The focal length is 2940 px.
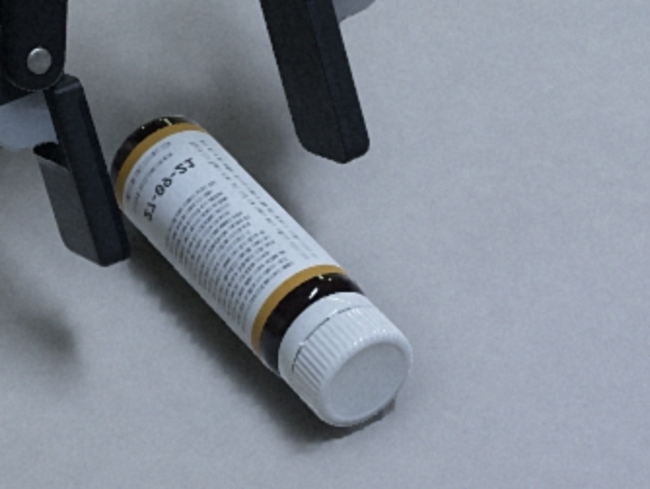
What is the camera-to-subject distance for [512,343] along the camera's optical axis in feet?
1.933

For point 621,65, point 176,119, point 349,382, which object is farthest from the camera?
point 621,65

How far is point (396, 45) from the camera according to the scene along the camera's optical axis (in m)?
0.658

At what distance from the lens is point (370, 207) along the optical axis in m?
0.619

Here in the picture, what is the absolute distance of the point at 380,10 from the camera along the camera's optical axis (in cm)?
66.7

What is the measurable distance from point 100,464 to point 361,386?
2.08 inches

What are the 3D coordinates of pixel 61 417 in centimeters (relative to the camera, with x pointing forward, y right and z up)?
(57.7, -5.2, -3.4)

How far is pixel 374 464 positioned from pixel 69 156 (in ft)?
0.274

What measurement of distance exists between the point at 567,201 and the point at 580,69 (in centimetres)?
4.4

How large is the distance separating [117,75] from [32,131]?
0.336ft

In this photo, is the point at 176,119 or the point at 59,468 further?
the point at 176,119

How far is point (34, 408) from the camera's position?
1.900 feet

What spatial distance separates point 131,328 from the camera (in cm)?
59.5

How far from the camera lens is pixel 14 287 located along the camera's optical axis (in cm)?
60.4

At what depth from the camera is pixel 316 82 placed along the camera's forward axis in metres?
0.582

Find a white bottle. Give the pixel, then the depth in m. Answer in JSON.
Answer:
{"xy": [211, 232], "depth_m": 0.582}

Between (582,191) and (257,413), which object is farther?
(582,191)

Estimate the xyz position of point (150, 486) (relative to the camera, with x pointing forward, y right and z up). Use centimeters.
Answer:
(56.3, -3.3, -4.6)
